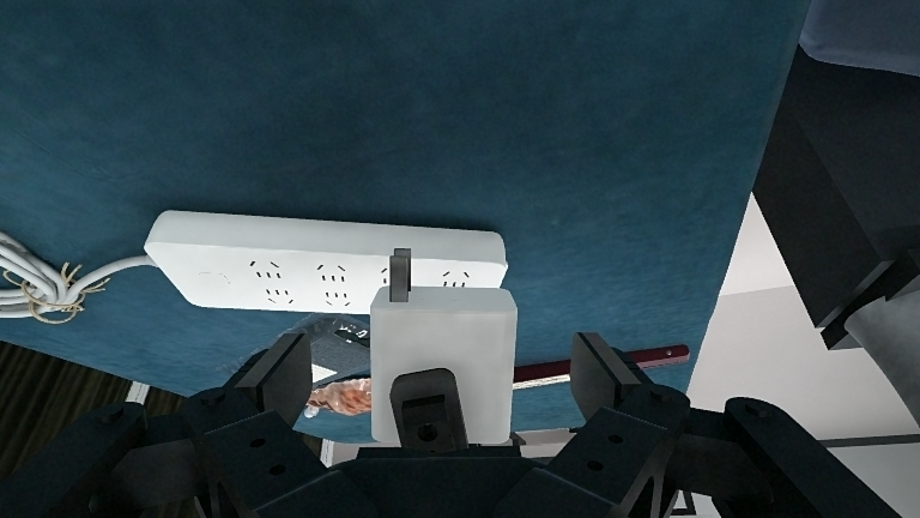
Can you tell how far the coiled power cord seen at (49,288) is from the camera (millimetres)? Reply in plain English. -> Somewhere near 347 millimeters.
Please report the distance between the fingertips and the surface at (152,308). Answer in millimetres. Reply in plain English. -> About 386 millimeters from the surface at (152,308).
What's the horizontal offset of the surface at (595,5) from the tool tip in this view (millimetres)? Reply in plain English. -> I'd say 63 millimeters to the right.
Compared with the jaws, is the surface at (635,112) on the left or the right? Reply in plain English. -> Confirmed: right.
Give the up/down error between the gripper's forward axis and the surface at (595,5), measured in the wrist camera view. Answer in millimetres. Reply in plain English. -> 126 millimeters up.
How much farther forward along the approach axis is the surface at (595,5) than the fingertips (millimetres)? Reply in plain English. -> Around 59 millimeters forward.
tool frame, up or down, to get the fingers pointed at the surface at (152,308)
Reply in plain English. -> Move the gripper down.
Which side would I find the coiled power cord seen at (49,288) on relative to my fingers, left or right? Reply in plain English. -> Confirmed: left.
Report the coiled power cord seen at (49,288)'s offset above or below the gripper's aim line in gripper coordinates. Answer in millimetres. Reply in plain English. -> Go 34 millimeters down.
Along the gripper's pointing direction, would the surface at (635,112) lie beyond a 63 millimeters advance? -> Yes
